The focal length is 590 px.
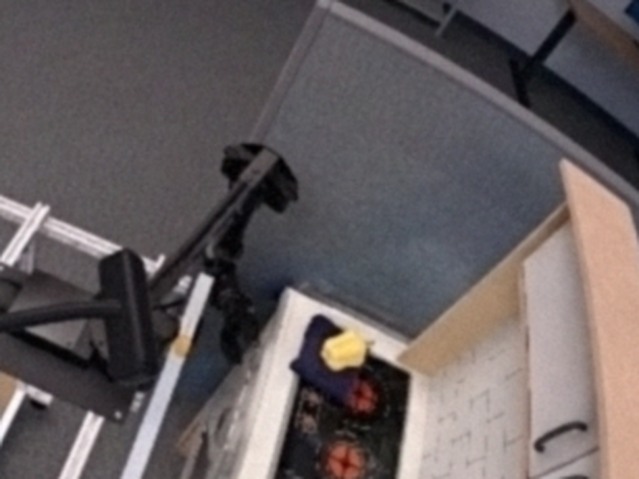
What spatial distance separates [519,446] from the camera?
0.65m

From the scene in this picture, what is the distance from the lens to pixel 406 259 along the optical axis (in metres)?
1.04

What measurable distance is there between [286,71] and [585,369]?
22.16 inches

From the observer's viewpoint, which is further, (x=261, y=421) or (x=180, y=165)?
(x=180, y=165)

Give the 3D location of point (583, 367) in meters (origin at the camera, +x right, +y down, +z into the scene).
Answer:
(0.261, 0.112, 0.531)

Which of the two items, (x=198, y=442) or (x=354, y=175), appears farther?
(x=198, y=442)

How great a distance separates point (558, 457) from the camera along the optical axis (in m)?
0.50

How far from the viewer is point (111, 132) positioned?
1921mm

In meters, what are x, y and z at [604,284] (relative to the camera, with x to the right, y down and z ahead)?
(0.275, 0.033, 0.525)

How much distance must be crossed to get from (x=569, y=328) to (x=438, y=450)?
32.8 centimetres

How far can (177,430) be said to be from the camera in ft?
4.54

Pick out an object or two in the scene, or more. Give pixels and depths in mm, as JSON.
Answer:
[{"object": "yellow bell pepper", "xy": [336, 350], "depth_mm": 805}]

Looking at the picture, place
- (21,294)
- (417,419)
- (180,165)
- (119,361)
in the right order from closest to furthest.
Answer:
1. (119,361)
2. (21,294)
3. (417,419)
4. (180,165)

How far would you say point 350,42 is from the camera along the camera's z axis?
800 mm

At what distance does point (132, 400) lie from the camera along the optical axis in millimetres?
654

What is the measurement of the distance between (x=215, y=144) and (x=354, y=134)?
4.235 feet

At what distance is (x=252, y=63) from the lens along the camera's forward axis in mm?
2554

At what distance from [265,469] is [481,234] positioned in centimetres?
52.8
